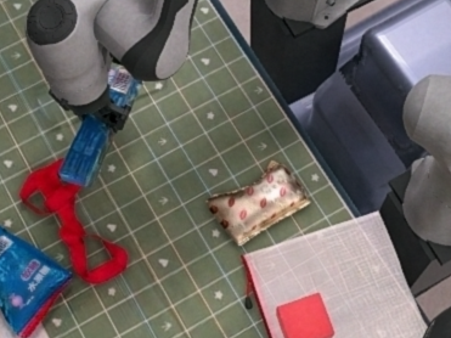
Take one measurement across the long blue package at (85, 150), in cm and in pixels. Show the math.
Actual span ≈ 5.7 cm
Edges: (71, 144), (103, 159)
Span in pixels = √((103 - 71)² + (159 - 144)²) = 35 px
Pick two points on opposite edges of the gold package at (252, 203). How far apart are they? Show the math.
Actual span ≈ 15.3 cm
Edges: (220, 224), (295, 178)
Span in pixels = √((295 - 220)² + (224 - 178)²) = 88 px
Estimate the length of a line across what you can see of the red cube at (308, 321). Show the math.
Actual span ≈ 7.9 cm
Edges: (282, 331), (328, 314)
Span in pixels = √((328 - 282)² + (331 - 314)²) = 49 px
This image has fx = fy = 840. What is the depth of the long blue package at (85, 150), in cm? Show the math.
Distance = focal length · actual span / span in pixels = 840 · 5.7 / 35 = 136.8 cm
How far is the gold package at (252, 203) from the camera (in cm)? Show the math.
Distance = focal length · actual span / span in pixels = 840 · 15.3 / 88 = 146.0 cm
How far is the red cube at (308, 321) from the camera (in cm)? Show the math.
Distance = focal length · actual span / span in pixels = 840 · 7.9 / 49 = 135.4 cm
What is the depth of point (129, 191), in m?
1.474
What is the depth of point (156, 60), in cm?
111.1
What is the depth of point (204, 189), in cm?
147.5
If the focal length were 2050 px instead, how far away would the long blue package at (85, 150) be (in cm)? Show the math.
Distance = focal length · actual span / span in pixels = 2050 · 5.7 / 35 = 333.9 cm
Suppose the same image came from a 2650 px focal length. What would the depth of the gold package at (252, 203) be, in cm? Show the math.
Distance = focal length · actual span / span in pixels = 2650 · 15.3 / 88 = 460.7 cm
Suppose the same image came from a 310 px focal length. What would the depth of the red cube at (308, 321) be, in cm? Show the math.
Distance = focal length · actual span / span in pixels = 310 · 7.9 / 49 = 50.0 cm
